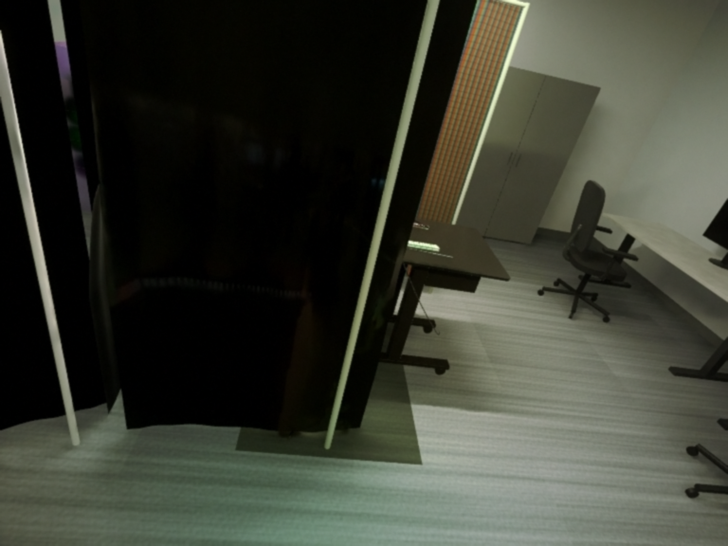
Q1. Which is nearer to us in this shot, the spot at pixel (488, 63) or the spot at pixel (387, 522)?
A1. The spot at pixel (387, 522).

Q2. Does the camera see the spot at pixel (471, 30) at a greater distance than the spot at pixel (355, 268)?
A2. Yes.

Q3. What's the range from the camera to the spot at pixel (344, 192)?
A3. 1.40 m.

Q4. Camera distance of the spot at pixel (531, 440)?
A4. 2.28 m.

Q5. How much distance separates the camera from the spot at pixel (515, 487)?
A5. 2.00 m.

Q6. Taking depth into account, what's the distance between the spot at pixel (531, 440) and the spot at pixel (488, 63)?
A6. 2.32 m.

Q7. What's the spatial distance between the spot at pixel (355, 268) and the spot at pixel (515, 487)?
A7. 1.40 m.

